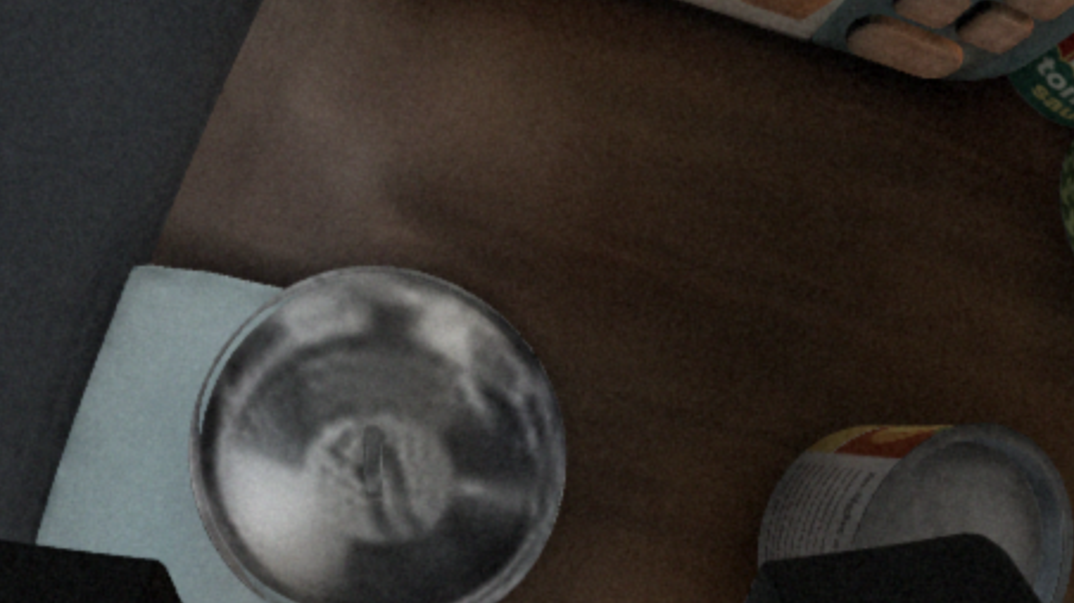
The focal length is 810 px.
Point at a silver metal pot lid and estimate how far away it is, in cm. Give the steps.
Pixel: (443, 414)
Edges: (202, 387), (558, 508)
Size in pixels = √((558 - 202)² + (508 - 387)²) = 376 px
Physical size ≈ 9.4 cm
Distance from the camera = focal length · physical size / size in pixels = 810 · 9.4 / 376 = 20.2 cm
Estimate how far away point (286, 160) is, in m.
0.215
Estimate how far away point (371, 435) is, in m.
0.179
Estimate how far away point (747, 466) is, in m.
0.200
